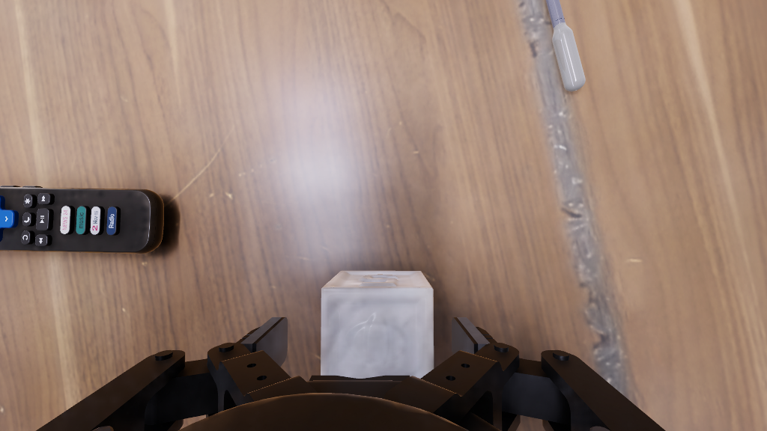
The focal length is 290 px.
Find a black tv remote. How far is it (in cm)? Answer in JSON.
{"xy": [49, 230], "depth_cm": 17.8}
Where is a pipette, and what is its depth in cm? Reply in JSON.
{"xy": [564, 48], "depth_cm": 18.5}
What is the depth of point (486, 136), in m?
0.19
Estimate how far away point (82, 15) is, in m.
0.20
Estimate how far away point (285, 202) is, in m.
0.20
